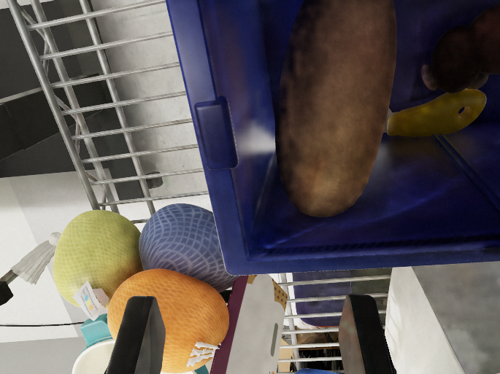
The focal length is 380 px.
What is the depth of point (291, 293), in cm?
86.3
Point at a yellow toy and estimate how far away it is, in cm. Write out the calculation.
Location: (447, 116)
Endpoints: (431, 100), (439, 132)
Size in the image = sqrt((439 - 431)**2 + (132 - 100)**2) = 33 px
True size ~ 2.1 cm
Depth = focal length * true size / size in the image = 380 * 2.1 / 33 = 24.2 cm
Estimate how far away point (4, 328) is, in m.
1.50
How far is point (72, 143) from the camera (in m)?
0.29
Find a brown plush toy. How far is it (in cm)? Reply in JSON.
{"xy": [472, 64], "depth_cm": 21.1}
